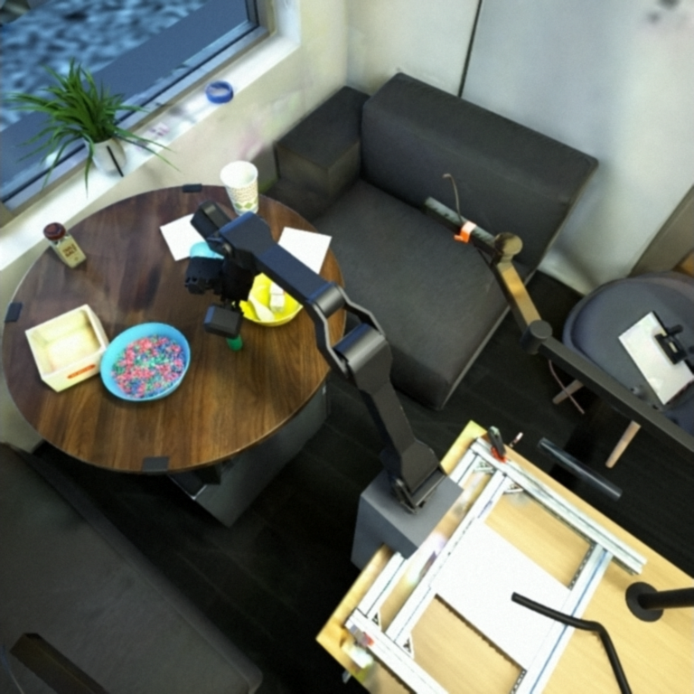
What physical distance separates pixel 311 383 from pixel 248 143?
54.15 inches

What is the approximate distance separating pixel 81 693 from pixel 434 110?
2004 millimetres

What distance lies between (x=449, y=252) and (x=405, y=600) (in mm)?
1394

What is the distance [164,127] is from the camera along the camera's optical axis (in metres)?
1.74

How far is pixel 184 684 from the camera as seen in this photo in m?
1.33

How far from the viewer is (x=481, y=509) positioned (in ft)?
3.69

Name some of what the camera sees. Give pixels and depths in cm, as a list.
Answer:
- blue bowl (144,328): 104.9 cm
- potted plant (90,110): 142.9 cm
- wooden box (79,354): 107.6 cm
- salt jar (70,251): 116.2 cm
- paper cup (243,200): 122.2 cm

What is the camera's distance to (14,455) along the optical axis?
161.6cm

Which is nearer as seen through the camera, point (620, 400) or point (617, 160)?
point (620, 400)

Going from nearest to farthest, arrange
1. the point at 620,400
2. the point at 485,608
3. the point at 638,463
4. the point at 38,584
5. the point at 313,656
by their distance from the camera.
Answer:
1. the point at 620,400
2. the point at 485,608
3. the point at 38,584
4. the point at 313,656
5. the point at 638,463

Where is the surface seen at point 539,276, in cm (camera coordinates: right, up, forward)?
(95.3, 35.2, 249.7)

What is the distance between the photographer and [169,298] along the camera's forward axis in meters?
1.16

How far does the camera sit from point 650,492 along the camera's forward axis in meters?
2.00

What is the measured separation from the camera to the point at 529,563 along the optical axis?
106.0 centimetres

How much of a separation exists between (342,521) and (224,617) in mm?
521

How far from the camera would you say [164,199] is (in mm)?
1310

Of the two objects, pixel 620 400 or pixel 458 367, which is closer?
pixel 620 400

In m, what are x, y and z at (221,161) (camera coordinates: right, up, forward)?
(-0.490, 0.727, 1.968)
